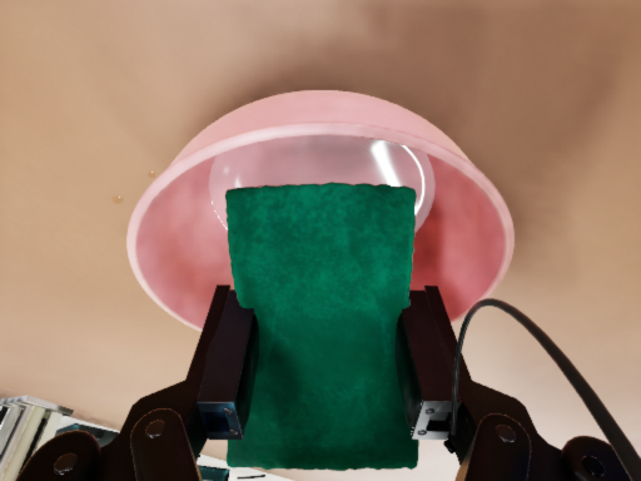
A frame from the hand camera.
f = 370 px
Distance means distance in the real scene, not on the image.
The point at 541,251 and the point at 119,311 are 282 mm apart.
Of the point at 279,242 and the point at 198,279, the one in front from the camera's view is the point at 279,242.
The point at 119,311 sits 273 mm from the camera.
Of the pair the point at 412,3 and the point at 490,442, the one farther out is the point at 412,3.
By my estimate, the point at 541,251 is 213 mm from the camera.
The estimated depth of the point at 507,134 from the camera is 155 mm.
